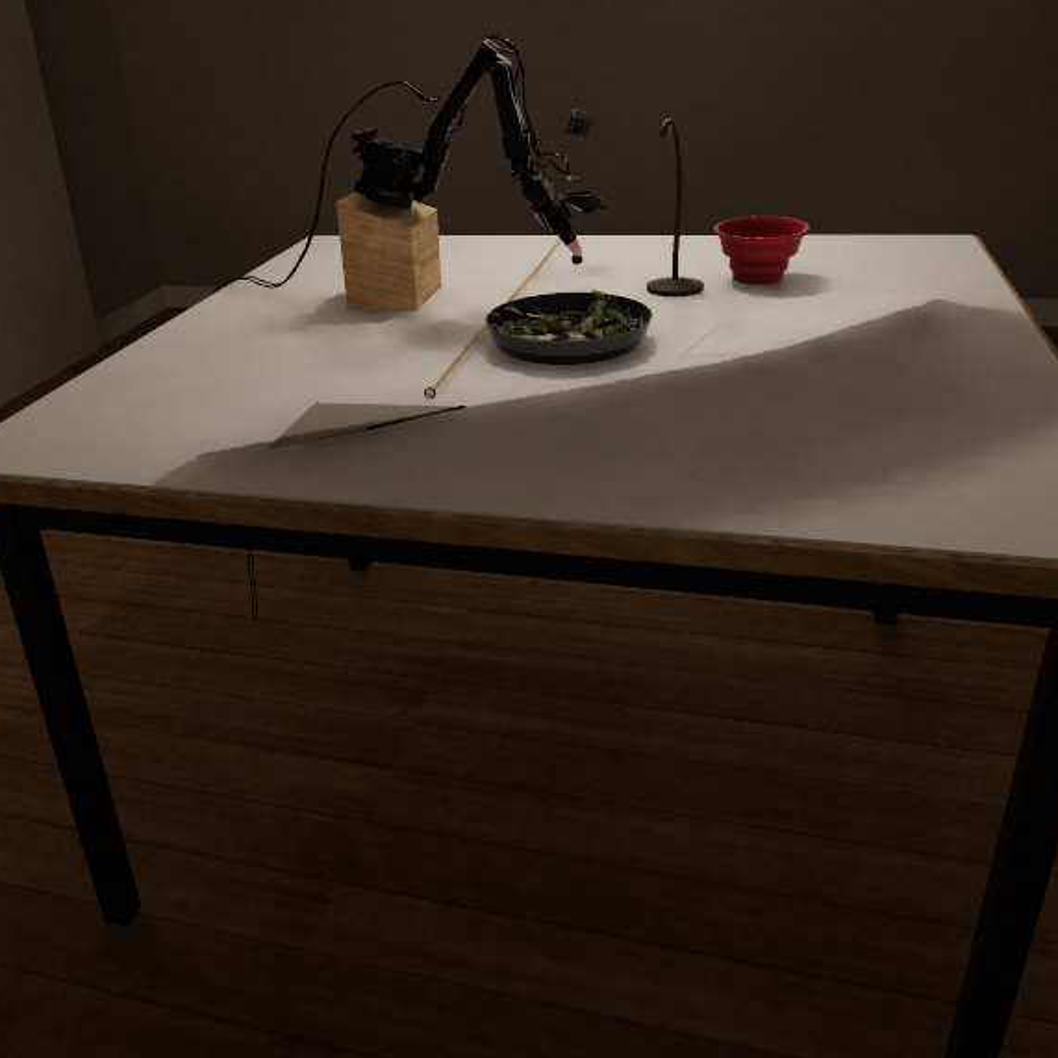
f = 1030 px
Edge to edge, the red ribbed cup at 742,243 spans about 0.4 feet.
